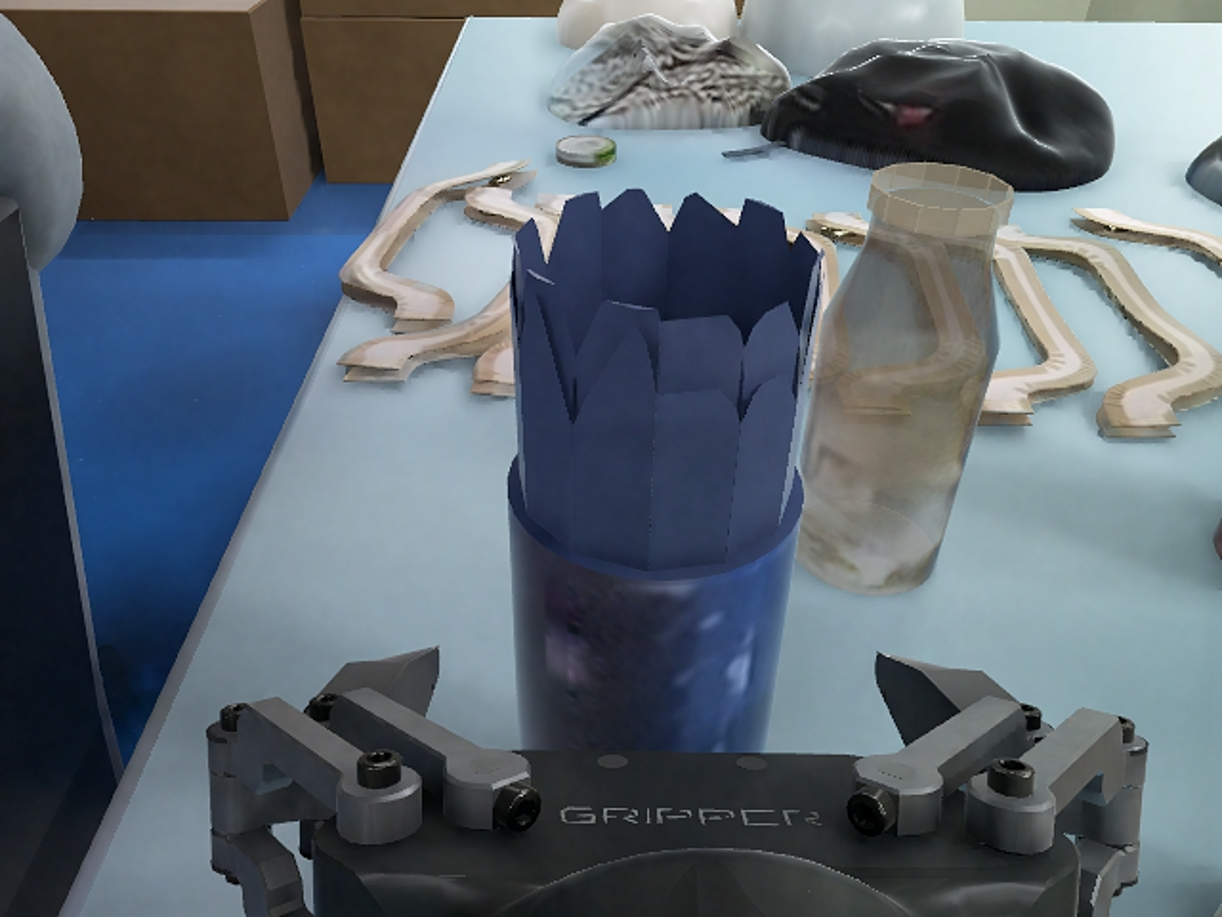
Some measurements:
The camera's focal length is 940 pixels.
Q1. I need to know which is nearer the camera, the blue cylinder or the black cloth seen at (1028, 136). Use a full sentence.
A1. Of the blue cylinder and the black cloth seen at (1028, 136), nearest the camera position is the blue cylinder.

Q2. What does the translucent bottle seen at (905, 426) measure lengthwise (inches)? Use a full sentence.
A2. Measured end to end, the translucent bottle seen at (905, 426) is approximately 6.6 in.

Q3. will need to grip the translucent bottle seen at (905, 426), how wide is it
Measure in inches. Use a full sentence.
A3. A grasp on the translucent bottle seen at (905, 426) requires a jaw opening of about 2.4 in.

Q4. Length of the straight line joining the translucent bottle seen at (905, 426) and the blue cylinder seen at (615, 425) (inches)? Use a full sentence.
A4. A straight line from the translucent bottle seen at (905, 426) to the blue cylinder seen at (615, 425) would be 7.8 in long.

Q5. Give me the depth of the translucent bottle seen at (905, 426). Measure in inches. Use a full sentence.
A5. The translucent bottle seen at (905, 426) sits 13.2 in from the camera.

